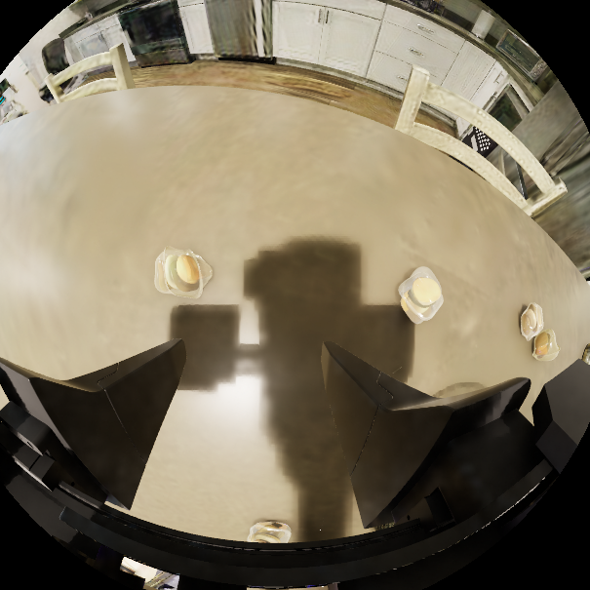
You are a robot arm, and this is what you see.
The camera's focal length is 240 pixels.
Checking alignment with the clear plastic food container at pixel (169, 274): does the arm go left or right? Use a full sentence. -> Compared with the jaws, the clear plastic food container at pixel (169, 274) is off to the left.
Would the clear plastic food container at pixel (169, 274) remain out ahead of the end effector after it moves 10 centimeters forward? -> no
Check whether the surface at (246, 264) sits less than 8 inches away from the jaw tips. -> yes
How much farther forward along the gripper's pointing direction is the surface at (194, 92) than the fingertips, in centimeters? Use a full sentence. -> The axial distance from the jaws to the surface at (194, 92) is 22.9 centimeters.
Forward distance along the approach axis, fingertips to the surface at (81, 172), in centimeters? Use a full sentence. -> The remaining forward travel before the fingers are even with the surface at (81, 172) is 16.7 centimeters.
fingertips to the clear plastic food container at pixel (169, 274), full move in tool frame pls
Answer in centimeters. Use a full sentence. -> You'd move 6.7 centimeters to the left, 1.9 centimeters up and 6.6 centimeters forward.
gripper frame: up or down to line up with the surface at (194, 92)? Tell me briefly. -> It's up in the gripper's frame.
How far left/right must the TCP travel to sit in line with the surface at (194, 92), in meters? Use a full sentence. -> The lateral shift required before the jaws line up with the surface at (194, 92) is 0.111 meters to the left.
